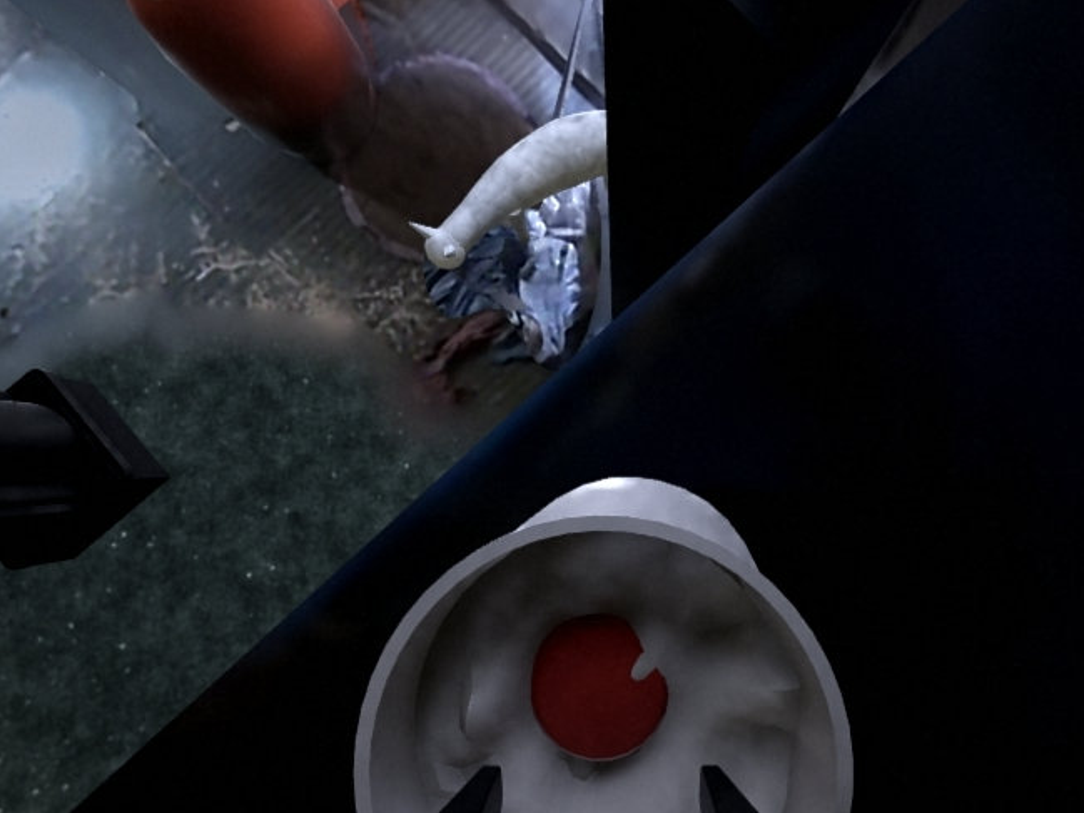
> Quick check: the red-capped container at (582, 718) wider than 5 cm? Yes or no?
No
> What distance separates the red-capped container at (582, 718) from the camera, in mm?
131 mm
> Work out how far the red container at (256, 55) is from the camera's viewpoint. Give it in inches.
31.6 in
